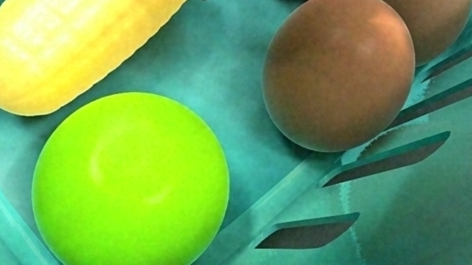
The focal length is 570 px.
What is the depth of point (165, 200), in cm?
14.5
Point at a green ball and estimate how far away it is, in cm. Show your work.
Location: (128, 212)
Edges: (32, 178), (229, 178)
Size in the image = 229 - 32 = 197 px
Real size: about 5.3 cm
Depth = focal length * real size / size in the image = 570 * 5.3 / 197 = 15.3 cm
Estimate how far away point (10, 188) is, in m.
0.183
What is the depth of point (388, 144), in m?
0.173
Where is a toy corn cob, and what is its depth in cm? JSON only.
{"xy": [34, 74], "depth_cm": 16.2}
